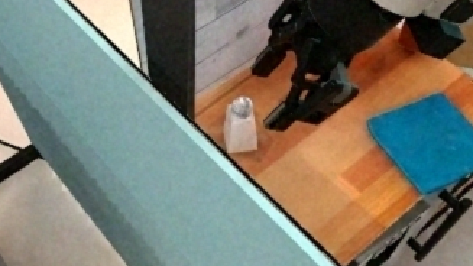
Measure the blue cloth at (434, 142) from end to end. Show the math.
Real span ≈ 10.5 cm
Endpoints: (402, 105), (463, 177)
Span in the image = √((463 - 402)² + (177 - 105)²) = 94 px
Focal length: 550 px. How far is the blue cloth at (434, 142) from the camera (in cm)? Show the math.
Depth = focal length × real span / span in the image = 550 × 10.5 / 94 = 61.4 cm
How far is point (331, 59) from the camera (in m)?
0.468
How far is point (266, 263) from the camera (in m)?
0.428
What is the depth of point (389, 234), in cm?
67.0
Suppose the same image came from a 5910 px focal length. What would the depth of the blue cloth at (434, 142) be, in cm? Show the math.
Depth = focal length × real span / span in the image = 5910 × 10.5 / 94 = 660.2 cm
